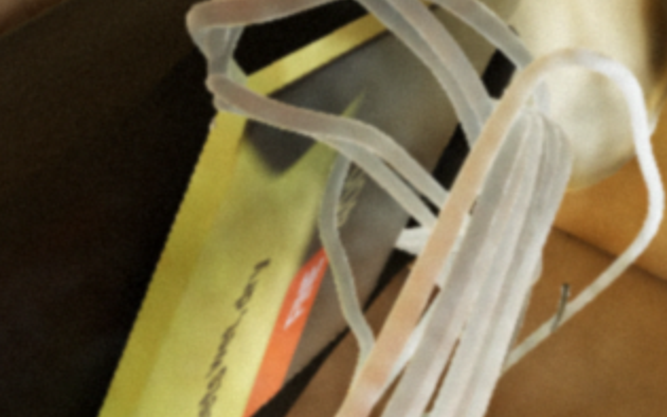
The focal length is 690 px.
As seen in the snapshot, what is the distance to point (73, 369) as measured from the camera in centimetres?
12.1

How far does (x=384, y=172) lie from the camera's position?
4.61 inches

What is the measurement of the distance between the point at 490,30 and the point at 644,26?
104 millimetres

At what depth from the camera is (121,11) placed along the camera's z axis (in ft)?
0.602

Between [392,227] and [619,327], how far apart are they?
0.494 ft

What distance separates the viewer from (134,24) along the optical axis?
0.563ft

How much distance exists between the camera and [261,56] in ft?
0.559

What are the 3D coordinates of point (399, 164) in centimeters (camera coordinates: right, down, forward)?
(1.1, -0.7, 11.2)

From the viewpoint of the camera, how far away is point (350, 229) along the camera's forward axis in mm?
157

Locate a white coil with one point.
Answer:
(511, 187)

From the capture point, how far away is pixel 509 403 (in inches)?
10.38

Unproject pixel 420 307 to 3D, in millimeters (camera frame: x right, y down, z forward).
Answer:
(10, 12, 79)

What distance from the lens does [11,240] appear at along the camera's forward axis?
0.123 metres
